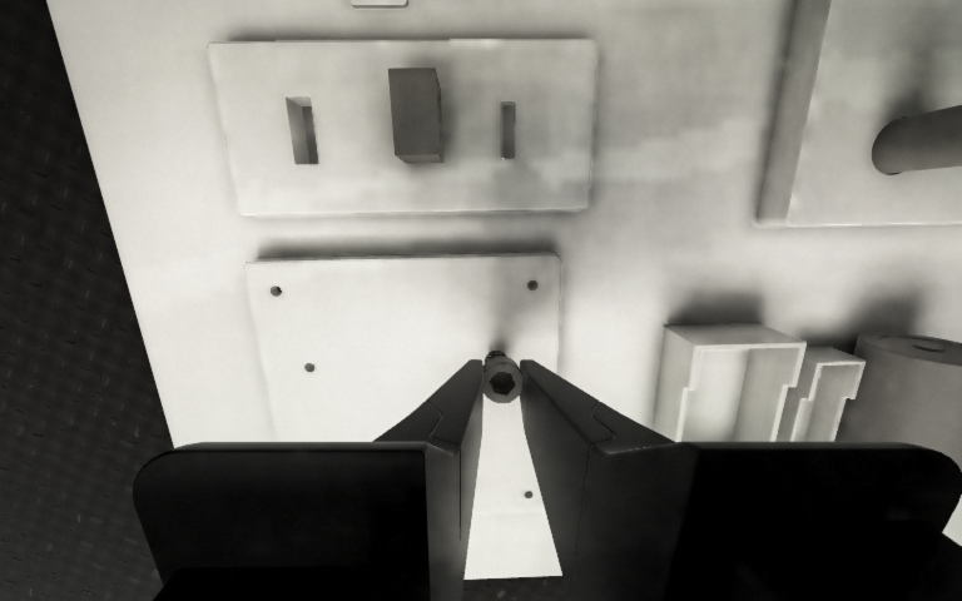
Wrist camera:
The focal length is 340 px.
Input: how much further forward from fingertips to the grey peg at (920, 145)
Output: 0.005 meters
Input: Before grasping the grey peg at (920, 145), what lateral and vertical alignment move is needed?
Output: Right 0.119 meters, up 0.069 meters
